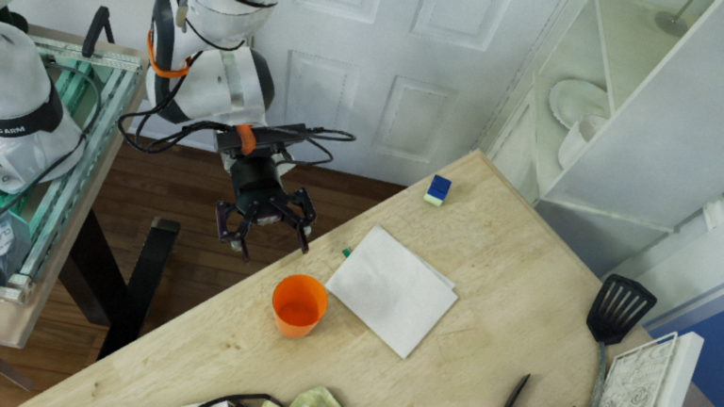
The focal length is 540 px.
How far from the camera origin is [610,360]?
2.871 feet

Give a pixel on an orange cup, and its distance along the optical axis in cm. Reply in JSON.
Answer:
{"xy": [292, 297], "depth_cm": 80.5}

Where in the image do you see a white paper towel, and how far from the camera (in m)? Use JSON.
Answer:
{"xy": [385, 282], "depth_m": 0.865}

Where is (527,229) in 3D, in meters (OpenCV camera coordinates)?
(0.301, 0.047, 0.976)

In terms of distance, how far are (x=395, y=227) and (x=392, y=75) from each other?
82.1 cm

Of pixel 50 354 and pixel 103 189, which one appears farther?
pixel 103 189

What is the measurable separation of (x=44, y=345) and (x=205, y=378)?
1.109 m

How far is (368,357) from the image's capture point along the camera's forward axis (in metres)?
0.800

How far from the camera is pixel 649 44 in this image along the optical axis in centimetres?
102.5

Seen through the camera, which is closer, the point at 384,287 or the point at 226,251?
the point at 384,287

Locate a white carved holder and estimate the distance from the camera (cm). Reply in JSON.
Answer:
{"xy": [644, 381], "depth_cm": 75.6}

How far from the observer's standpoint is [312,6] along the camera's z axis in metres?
1.460

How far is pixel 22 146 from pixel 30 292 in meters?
0.222

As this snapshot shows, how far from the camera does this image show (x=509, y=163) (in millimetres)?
1386

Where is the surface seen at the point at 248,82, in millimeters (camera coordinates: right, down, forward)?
(-168, -179, 792)

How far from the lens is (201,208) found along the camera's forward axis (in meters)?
1.896

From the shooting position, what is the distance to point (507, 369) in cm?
83.3

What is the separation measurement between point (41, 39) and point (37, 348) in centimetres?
97.4

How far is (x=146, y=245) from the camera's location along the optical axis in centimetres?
166.6

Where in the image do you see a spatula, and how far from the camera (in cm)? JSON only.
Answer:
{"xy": [612, 333], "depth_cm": 89.7}

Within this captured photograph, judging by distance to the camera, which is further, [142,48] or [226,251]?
[226,251]
